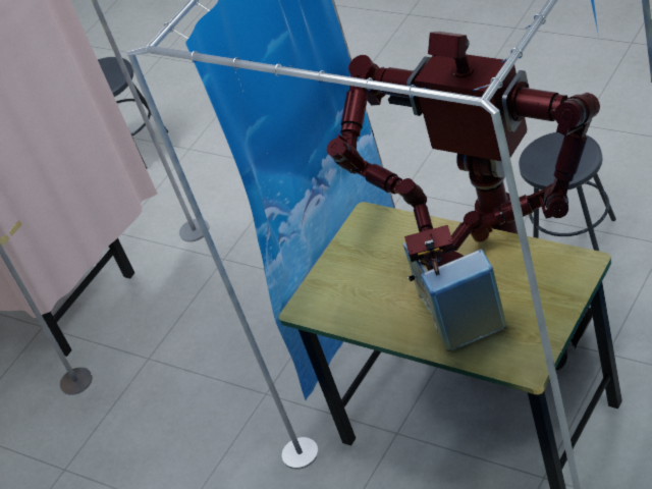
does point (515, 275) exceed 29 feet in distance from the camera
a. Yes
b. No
b
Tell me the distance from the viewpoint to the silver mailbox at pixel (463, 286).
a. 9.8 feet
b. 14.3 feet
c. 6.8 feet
b
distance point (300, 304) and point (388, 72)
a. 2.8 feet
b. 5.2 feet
a
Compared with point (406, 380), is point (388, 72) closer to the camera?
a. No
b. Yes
b
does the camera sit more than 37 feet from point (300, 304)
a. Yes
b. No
b
